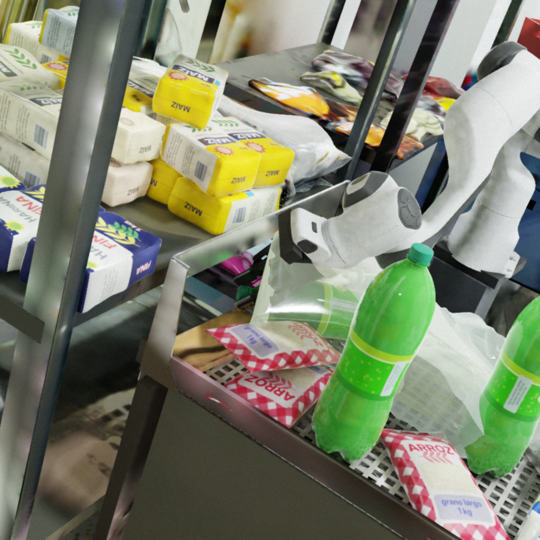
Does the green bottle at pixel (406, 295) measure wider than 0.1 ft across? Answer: Yep
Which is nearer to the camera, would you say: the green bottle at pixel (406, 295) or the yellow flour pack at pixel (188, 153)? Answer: The green bottle
